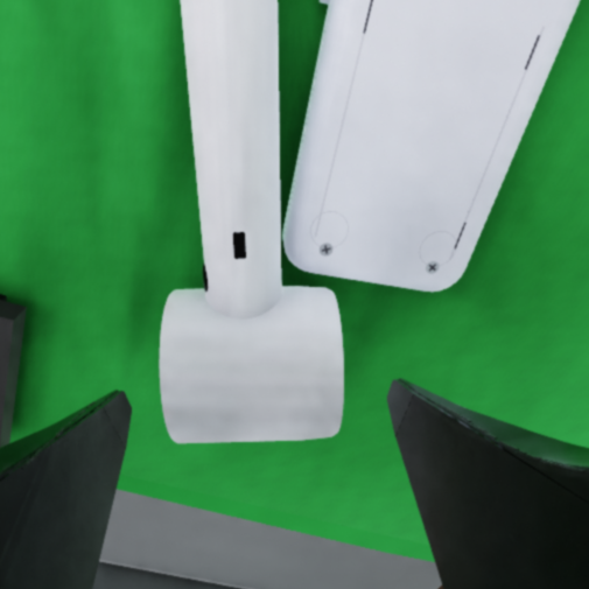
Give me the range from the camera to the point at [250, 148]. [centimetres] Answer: 12.2 centimetres.
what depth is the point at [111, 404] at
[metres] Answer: 0.128 metres.
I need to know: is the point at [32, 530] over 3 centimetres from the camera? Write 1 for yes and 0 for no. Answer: 1
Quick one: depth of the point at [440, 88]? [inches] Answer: 5.3 inches.
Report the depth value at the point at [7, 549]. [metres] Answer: 0.075 metres.
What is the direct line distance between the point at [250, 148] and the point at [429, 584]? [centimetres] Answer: 77.0 centimetres.
